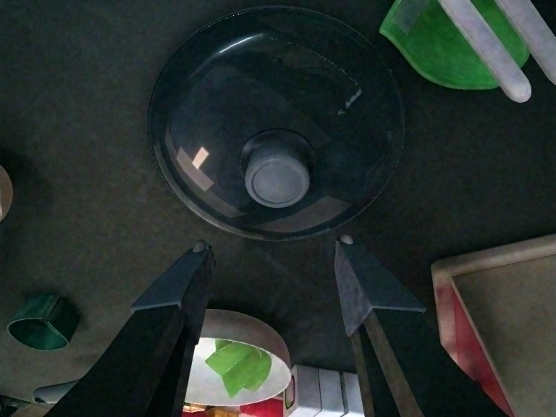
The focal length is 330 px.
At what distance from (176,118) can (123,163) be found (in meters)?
0.048

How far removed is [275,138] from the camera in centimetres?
13.4

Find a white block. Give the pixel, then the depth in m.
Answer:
(332, 396), 0.292 m

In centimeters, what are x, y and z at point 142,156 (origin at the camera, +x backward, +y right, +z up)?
(-16.0, -6.5, 2.5)

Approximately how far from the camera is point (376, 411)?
0.084 meters

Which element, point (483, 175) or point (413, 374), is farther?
point (483, 175)

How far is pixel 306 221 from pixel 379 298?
8.7 centimetres

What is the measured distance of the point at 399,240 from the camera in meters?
0.198

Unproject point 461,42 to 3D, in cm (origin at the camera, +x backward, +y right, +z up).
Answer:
(-12.4, 6.9, 6.2)

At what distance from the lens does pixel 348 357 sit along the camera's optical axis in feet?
0.976

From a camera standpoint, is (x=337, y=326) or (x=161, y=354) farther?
(x=337, y=326)

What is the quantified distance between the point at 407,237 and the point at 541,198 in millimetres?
71

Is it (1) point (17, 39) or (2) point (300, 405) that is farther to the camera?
(2) point (300, 405)

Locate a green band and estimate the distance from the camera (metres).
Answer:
[37, 331], 0.250 metres

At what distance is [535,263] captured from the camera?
19.1 centimetres

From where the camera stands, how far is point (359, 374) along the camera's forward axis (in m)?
0.095

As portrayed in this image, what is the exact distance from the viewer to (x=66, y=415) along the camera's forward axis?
6.1 cm

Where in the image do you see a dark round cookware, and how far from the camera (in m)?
(286, 120), 0.131 m

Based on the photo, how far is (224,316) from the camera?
8.78 inches

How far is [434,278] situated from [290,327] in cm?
11.5
